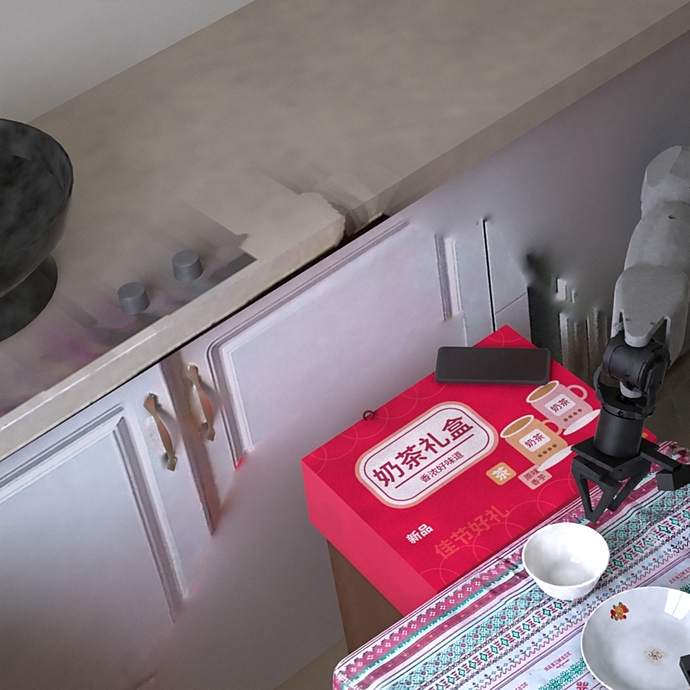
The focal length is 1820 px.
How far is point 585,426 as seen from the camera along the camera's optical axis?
100.96 inches

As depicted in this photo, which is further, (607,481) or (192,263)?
(192,263)

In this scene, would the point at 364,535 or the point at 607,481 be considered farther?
the point at 364,535

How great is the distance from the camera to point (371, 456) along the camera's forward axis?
2557mm

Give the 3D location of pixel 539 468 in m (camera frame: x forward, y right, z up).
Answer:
(2.512, 0.269, -0.170)

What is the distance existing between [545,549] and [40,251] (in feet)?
2.46

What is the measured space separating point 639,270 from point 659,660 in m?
0.49

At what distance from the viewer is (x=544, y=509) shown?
2.45 m

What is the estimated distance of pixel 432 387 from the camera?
8.699ft

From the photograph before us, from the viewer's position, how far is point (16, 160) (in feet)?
8.18

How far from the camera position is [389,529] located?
2451mm

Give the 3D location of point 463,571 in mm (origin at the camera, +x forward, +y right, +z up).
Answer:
(2384, 155, -297)

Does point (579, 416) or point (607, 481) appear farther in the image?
point (579, 416)

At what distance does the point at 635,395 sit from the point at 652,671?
1.102 feet

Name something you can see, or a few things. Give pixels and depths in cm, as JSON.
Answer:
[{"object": "black phone", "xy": [473, 368], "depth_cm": 266.2}, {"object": "white bowl", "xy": [568, 552], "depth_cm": 235.5}]

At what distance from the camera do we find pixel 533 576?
228.3 cm

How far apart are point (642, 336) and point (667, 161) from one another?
0.43 meters

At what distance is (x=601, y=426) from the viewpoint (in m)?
2.26
